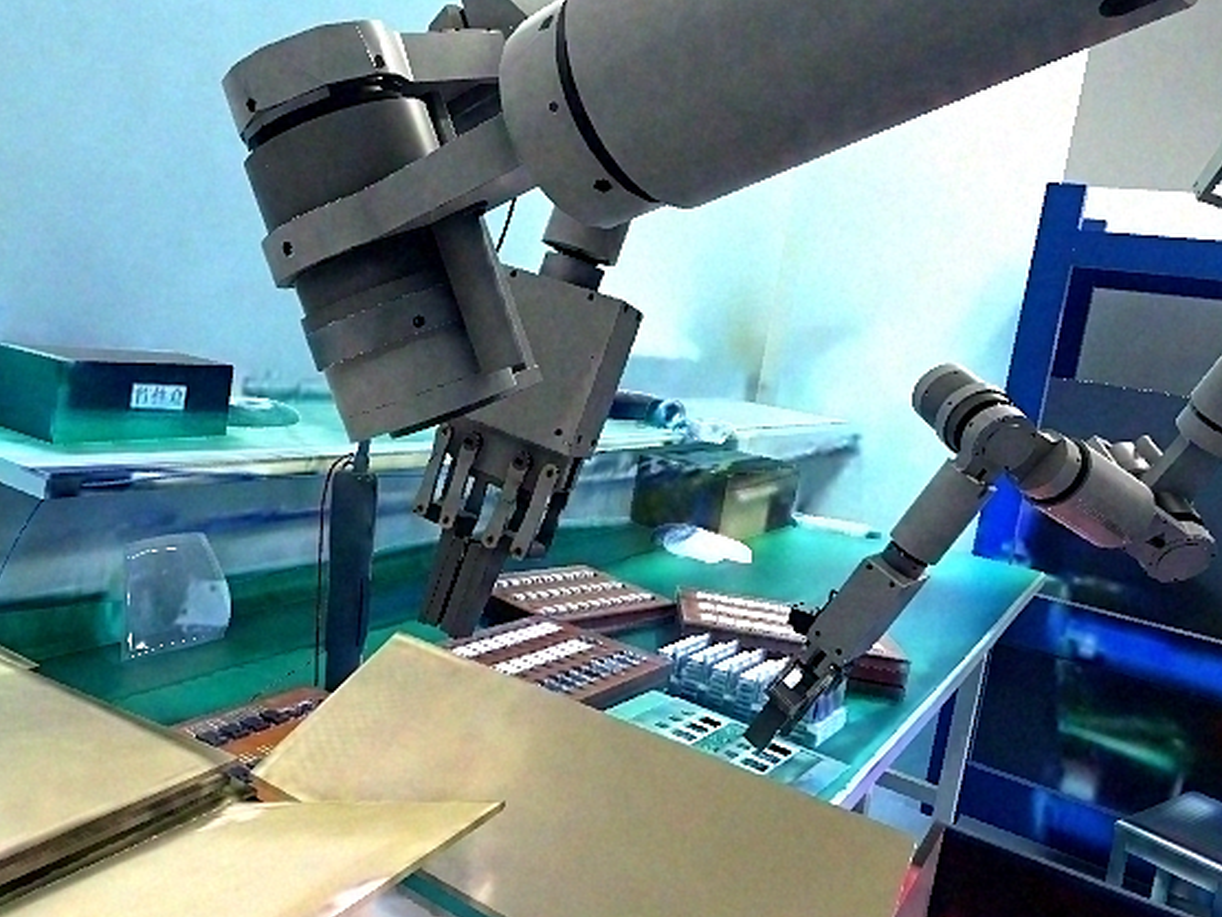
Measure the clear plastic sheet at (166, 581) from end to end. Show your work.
True size ≈ 12.9 cm
Opposite edges: (157, 536), (180, 648)
Size in the image = √((180 - 157)² + (648 - 536)²) = 114 px
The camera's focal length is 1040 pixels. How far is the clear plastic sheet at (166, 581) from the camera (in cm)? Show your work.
Depth = focal length × true size / size in the image = 1040 × 12.9 / 114 = 117.7 cm
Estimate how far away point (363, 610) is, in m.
0.976
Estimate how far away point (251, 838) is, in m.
0.382
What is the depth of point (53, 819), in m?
0.388
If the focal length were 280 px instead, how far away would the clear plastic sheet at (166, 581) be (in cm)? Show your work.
Depth = focal length × true size / size in the image = 280 × 12.9 / 114 = 31.7 cm
